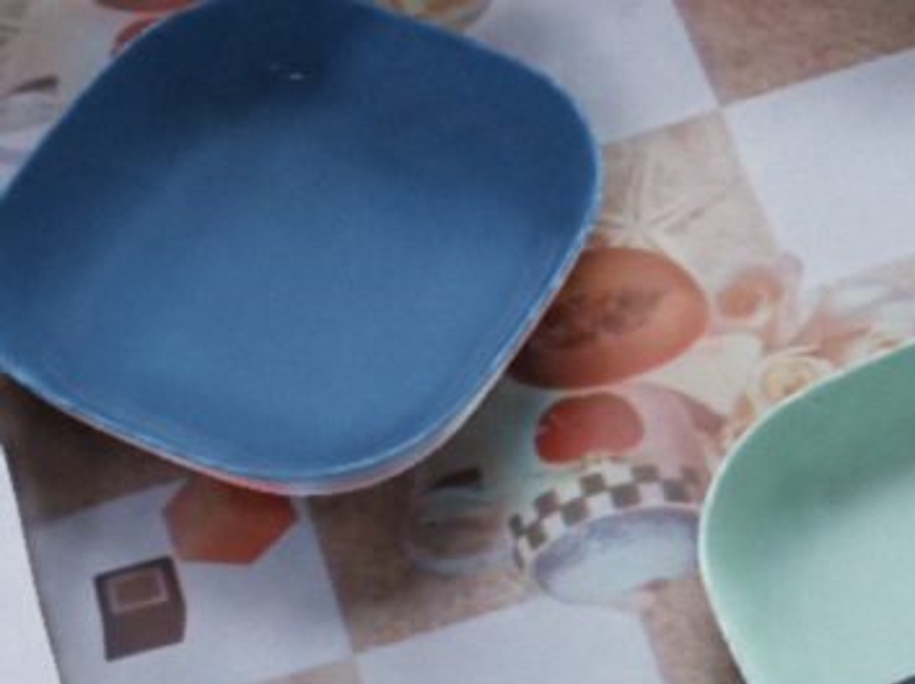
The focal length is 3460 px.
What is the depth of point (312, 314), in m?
0.875
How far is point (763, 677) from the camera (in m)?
0.792
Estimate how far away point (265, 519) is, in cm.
84.7
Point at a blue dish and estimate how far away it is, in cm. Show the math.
Position in the image: (371, 250)
Edges: (47, 131), (526, 336)
Apparent size = sqrt((526 - 47)^2 + (336 - 131)^2) = 521 px
Actual size ≈ 13.6 cm
Depth = focal length * actual size / apparent size = 3460 * 13.6 / 521 = 90.3 cm
